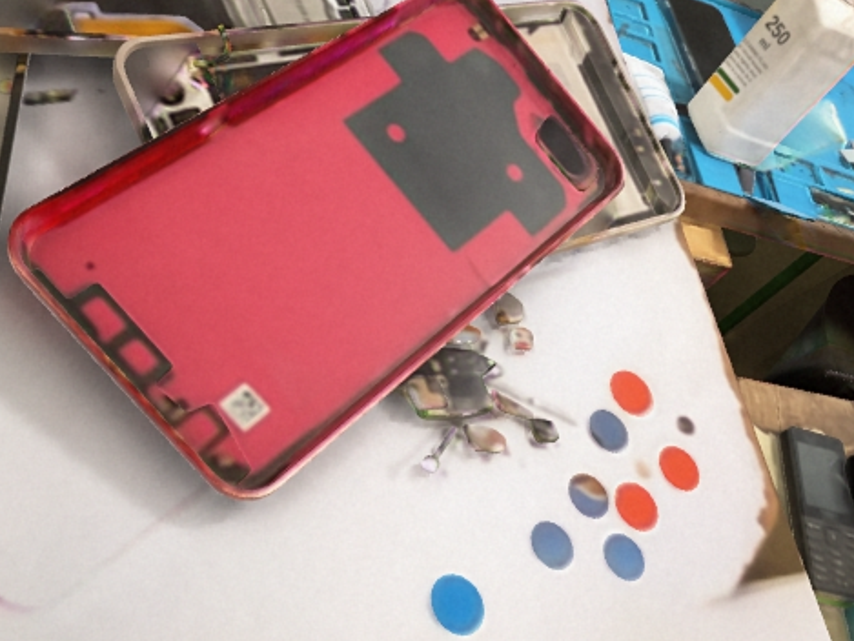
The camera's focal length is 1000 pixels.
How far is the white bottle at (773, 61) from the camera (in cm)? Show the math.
Physical size ≈ 8.4 cm
Edge pixels: (746, 35), (817, 102)
Apparent size = sqrt((817 - 746)^2 + (102 - 35)^2) = 98 px
Depth = focal length * physical size / apparent size = 1000 * 8.4 / 98 = 85.7 cm
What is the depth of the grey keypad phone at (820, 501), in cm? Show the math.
Physical size ≈ 13.5 cm
Edge pixels: (807, 430), (840, 608)
Apparent size = sqrt((840 - 807)^2 + (608 - 430)^2) = 181 px
Depth = focal length * physical size / apparent size = 1000 * 13.5 / 181 = 74.6 cm
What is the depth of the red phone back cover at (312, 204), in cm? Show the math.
Physical size ≈ 7.8 cm
Edge pixels: (222, 100), (438, 349)
Apparent size = sqrt((438 - 222)^2 + (349 - 100)^2) = 330 px
Depth = focal length * physical size / apparent size = 1000 * 7.8 / 330 = 23.6 cm
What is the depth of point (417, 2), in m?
0.28
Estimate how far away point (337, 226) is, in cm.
24.4
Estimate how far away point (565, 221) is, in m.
0.28
